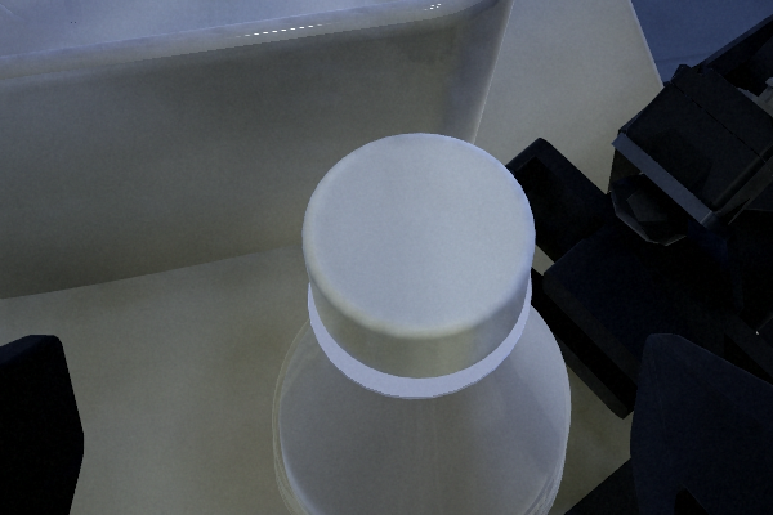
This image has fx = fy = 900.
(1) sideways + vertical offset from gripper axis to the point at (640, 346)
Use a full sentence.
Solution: The sideways and vertical offset from the gripper's axis to the point at (640, 346) is 2.5 inches to the right and 3.2 inches down.
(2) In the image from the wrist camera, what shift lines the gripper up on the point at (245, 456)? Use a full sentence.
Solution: In the plane perpendicular to the gripper's axis, the tool must move to align with the point at (245, 456) by 2.2 inches to the left and 6.9 inches down.
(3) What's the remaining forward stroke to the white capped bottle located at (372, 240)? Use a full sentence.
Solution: The axial distance from the jaws to the white capped bottle located at (372, 240) is 1.2 inches.
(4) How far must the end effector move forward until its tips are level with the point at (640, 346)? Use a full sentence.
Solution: The approach depth from the fingertips to the point at (640, 346) is about 4.7 inches.
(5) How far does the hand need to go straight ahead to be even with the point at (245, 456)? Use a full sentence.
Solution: For the fingertips to be even with the point at (245, 456), the arm must advance 7.1 inches.
